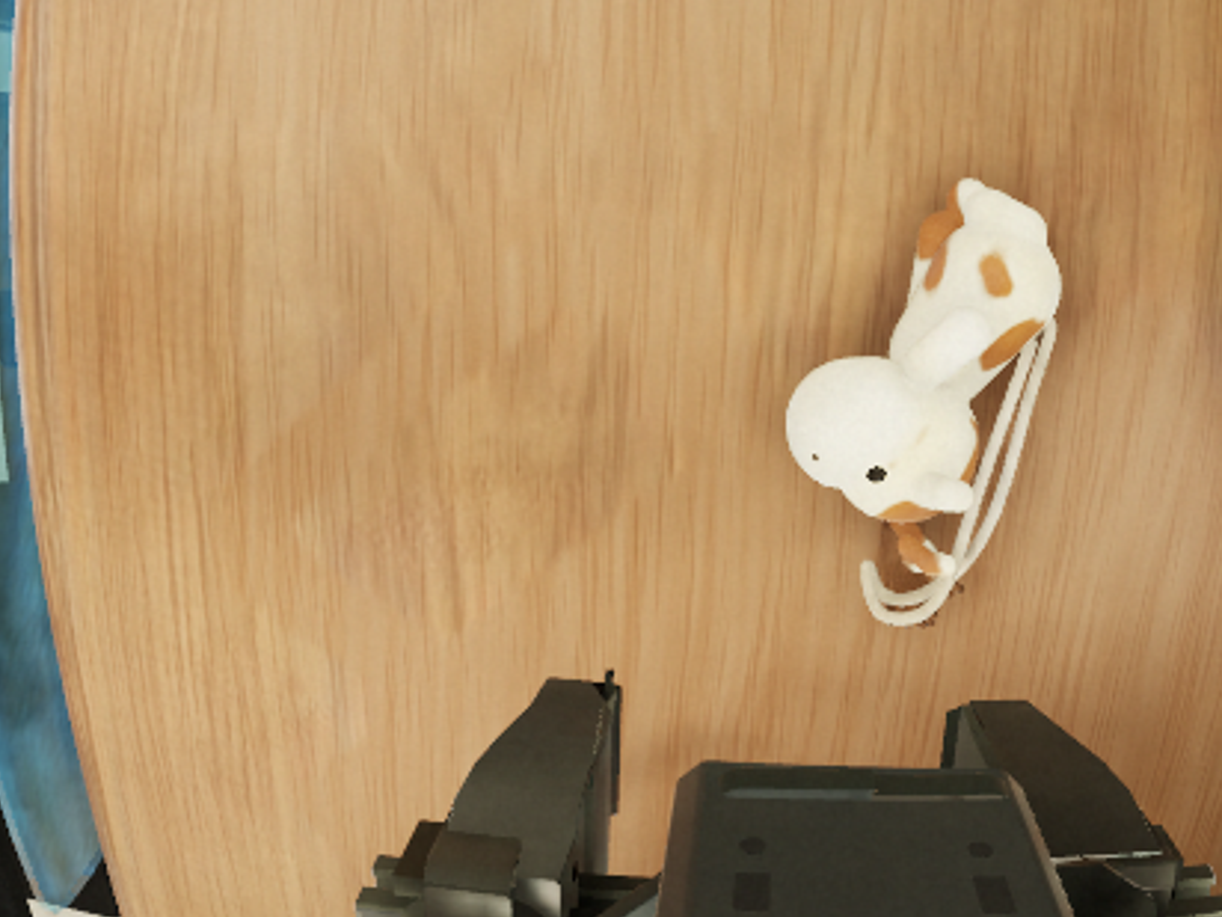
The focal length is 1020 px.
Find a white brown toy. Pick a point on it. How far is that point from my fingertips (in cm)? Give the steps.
Where the fingertips would meet: at (781, 747), depth ~ 14.6 cm
White brown toy: at (923, 434), depth ~ 17.5 cm
Forward = object depth - fingertip depth = 17.5 - 14.6 = 2.9 cm
Right of the fingertips ~ 2.7 cm
Down from the fingertips ~ -4.7 cm
Total distance = sqrt(forward**2 + right**2 + down**2) = sqrt(2.9**2 + 2.7**2 + (-4.7)**2) = 6.1 cm
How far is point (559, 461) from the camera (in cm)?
20.4
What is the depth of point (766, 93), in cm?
18.6
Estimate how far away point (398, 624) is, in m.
0.213
